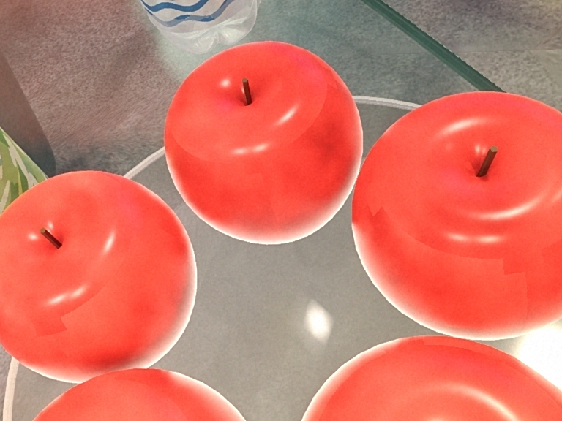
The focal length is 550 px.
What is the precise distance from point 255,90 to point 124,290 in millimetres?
75

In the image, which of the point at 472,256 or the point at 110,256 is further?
the point at 110,256

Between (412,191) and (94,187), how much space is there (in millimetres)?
93

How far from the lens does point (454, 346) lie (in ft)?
0.397

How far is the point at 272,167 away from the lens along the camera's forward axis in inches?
6.41

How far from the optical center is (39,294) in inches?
5.82

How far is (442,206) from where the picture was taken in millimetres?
135

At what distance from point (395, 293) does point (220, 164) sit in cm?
6.2

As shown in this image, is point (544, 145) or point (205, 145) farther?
point (205, 145)

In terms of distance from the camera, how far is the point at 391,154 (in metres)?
0.148

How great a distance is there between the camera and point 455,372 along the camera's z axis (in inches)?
4.48

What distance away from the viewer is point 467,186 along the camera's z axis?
138 mm

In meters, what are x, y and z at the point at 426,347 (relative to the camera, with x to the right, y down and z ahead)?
(0.031, 0.030, 0.121)

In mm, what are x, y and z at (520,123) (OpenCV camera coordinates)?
(60, -22, 143)

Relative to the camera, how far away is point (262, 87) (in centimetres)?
17.5

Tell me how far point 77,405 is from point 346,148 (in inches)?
4.17

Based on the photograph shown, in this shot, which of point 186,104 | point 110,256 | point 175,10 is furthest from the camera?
point 175,10
